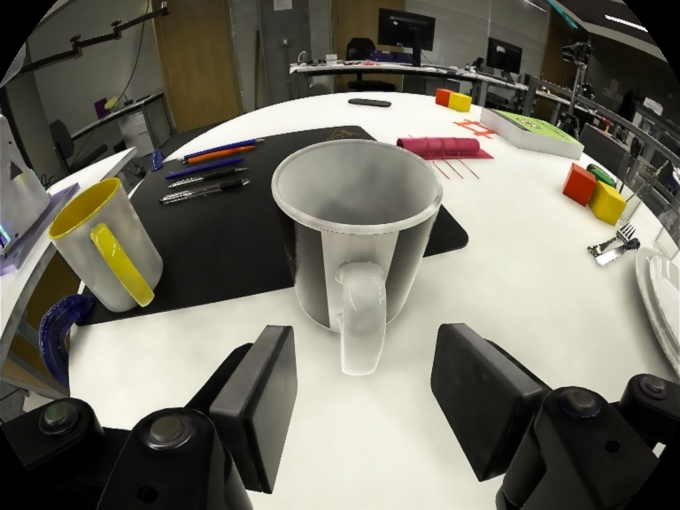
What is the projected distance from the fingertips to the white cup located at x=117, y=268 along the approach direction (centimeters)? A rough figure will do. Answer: About 6 centimeters.
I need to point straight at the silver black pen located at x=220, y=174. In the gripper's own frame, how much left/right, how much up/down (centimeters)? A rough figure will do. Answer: Left: 18 centimeters, up: 11 centimeters.
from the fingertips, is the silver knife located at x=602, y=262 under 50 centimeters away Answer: Yes.
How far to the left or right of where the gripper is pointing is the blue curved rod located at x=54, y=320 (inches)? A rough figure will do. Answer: Left: 11 inches.
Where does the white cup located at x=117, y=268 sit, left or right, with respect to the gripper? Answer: Left.
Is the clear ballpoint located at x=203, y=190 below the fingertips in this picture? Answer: No.
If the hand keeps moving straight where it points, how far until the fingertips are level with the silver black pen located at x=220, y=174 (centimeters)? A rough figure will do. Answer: About 28 centimeters.
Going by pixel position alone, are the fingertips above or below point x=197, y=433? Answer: Above.
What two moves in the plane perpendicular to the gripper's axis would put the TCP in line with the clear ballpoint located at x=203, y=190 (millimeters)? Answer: Left: 186 millimeters, up: 81 millimeters.
